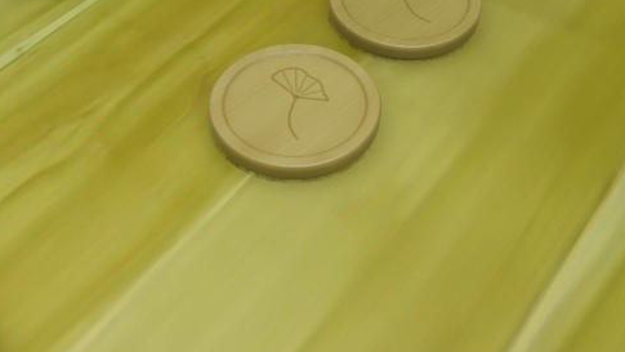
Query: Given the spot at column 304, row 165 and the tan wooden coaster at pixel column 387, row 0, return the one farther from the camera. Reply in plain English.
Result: The tan wooden coaster at pixel column 387, row 0 is further away.
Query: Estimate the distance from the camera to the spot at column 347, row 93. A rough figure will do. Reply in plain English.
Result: Looks like 38 cm.
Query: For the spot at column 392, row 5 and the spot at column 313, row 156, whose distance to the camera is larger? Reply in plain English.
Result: It's the spot at column 392, row 5.
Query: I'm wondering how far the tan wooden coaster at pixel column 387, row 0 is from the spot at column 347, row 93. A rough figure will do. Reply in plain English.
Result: It comes to 7 cm.
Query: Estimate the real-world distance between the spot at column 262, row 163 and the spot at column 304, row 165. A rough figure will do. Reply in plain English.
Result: About 2 cm.
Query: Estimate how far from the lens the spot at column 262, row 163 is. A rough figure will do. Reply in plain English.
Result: The camera is 35 cm from the spot at column 262, row 163.
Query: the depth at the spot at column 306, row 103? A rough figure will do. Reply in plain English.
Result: The spot at column 306, row 103 sits about 37 cm away.
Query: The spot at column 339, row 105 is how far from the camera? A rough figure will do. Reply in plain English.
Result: It's 37 cm away.
